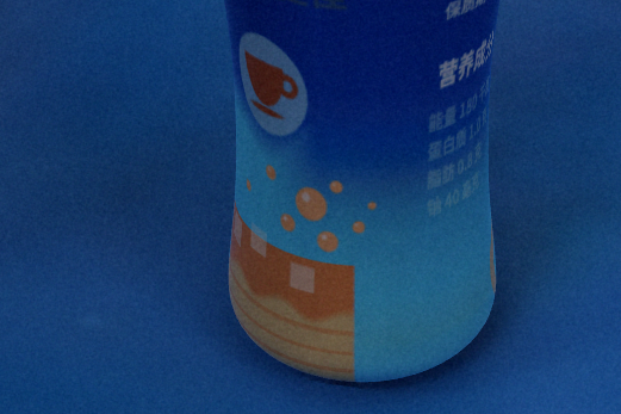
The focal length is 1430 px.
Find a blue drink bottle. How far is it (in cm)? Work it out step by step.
Position in the image: (383, 104)
Endpoints: (236, 130), (488, 130)
Span in the image = 488 - 236 = 252 px
Actual span ~ 5.2 cm
Depth = focal length * actual span / span in the image = 1430 * 5.2 / 252 = 29.5 cm
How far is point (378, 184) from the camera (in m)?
0.29
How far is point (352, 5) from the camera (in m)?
0.26
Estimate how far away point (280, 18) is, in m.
0.27
